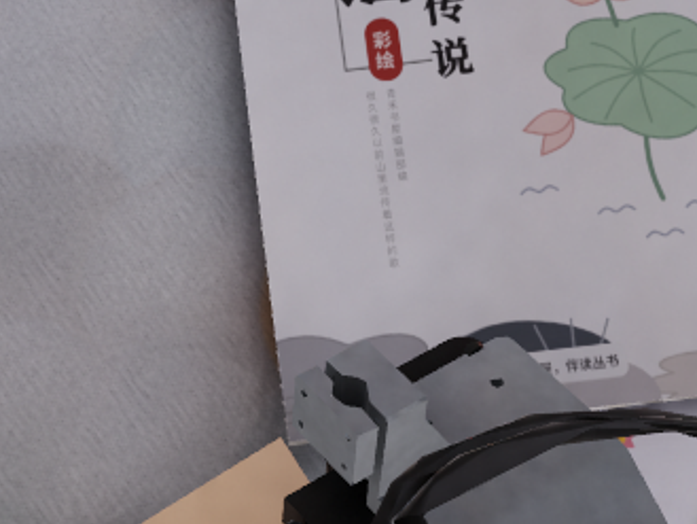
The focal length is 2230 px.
Operator: How much is the distance from pixel (647, 312) to pixel (187, 15)? Measure in m.
Robot: That's roughly 0.152 meters.
Operator: If you measured straight from pixel (198, 247) to pixel (517, 196) with a ruler, what would you get? Measure in m.
Robot: Just about 0.088 meters.
Operator: Which lies at the greater depth: pixel (386, 425) or pixel (517, 196)?
Robot: Pixel (517, 196) is more distant.
Operator: What's the range from the camera to pixel (231, 268)? Measure in m.
Robot: Roughly 0.606 meters.
